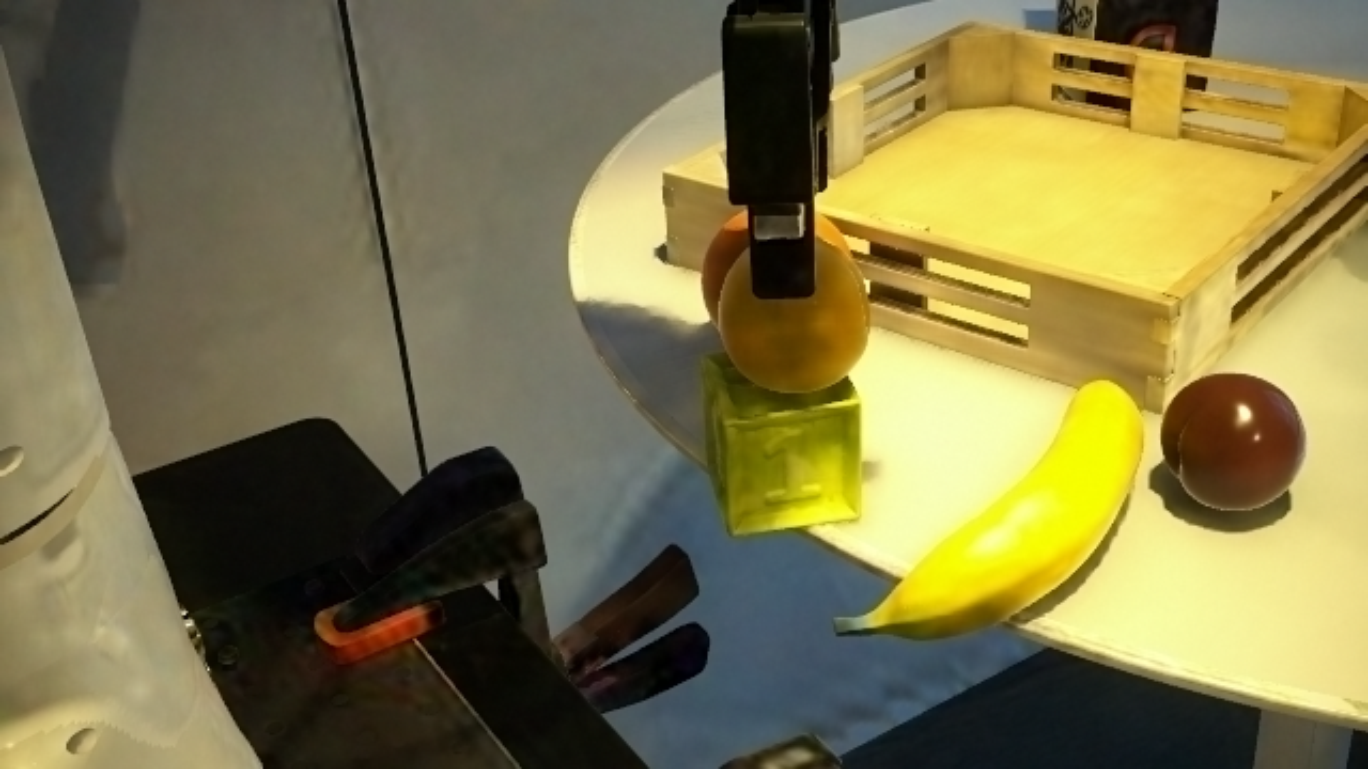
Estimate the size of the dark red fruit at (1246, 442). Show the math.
True size ≈ 5.2 cm
Endpoints: (1161, 442), (1306, 442)
Size in pixels = 1306 - 1161 = 145 px
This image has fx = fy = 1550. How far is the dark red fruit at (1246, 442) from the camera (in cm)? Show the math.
Distance = focal length × true size / size in pixels = 1550 × 5.2 / 145 = 55.6 cm
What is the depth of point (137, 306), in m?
1.271
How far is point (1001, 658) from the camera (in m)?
2.119
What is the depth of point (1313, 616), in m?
0.541
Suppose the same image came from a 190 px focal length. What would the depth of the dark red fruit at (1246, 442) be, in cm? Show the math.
Distance = focal length × true size / size in pixels = 190 × 5.2 / 145 = 6.8 cm
